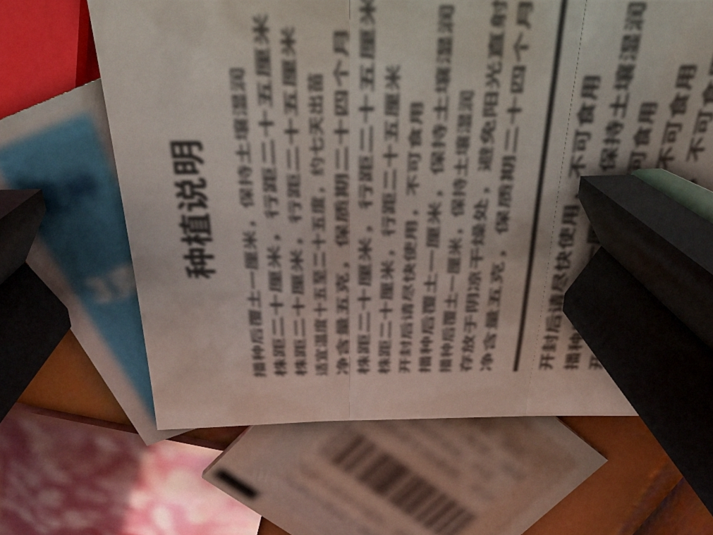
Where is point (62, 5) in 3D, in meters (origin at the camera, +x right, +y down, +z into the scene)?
(-0.040, -0.036, 0.087)

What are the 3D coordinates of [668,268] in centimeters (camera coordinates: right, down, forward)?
(3.3, 0.0, 6.7)

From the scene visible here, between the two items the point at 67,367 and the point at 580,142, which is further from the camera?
the point at 67,367

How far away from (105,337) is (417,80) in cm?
6.5

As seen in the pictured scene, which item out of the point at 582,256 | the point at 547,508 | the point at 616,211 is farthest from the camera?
the point at 547,508

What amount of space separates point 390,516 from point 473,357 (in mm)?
41

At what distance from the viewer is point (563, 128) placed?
0.302 feet

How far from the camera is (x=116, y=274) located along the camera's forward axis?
0.100 metres

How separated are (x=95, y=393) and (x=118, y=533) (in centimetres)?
3.1

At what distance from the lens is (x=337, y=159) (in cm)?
9.2

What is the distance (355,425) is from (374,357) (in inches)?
0.74

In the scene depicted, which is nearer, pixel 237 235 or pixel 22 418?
pixel 237 235

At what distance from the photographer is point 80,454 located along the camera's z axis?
0.122 metres

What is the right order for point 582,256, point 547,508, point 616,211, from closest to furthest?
1. point 616,211
2. point 582,256
3. point 547,508

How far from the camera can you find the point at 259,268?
99 mm

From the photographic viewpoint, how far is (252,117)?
0.290ft

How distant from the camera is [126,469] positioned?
124 mm

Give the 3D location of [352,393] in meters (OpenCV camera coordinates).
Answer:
(-0.001, 0.022, 0.110)

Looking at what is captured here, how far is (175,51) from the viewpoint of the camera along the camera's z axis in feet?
0.275

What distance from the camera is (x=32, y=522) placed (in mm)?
128

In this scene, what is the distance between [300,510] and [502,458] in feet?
0.134

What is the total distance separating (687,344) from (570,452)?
6.2 cm

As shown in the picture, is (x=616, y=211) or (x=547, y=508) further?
(x=547, y=508)
